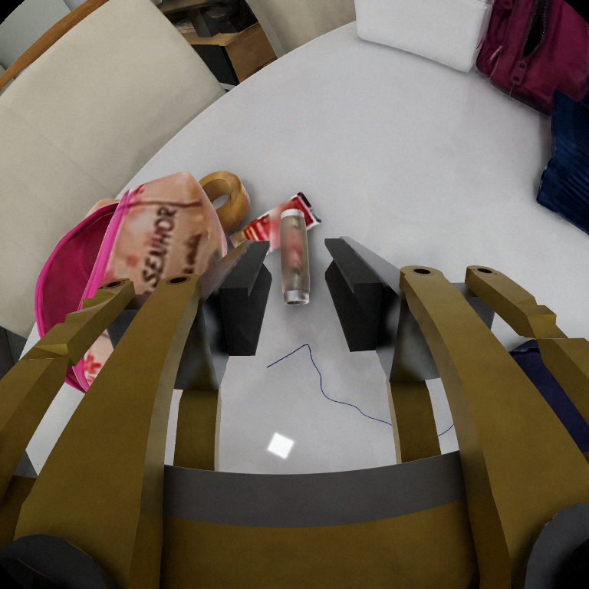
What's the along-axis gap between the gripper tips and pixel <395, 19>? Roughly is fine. About 0.17 metres
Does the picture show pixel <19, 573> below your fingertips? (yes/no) Yes
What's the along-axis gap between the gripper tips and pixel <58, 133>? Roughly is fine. About 0.12 metres
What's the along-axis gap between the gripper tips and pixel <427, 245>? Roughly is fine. About 0.04 metres
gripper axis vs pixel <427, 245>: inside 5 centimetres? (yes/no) No
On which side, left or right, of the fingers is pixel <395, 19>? Right
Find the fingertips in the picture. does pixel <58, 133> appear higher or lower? Higher
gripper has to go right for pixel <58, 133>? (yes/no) No
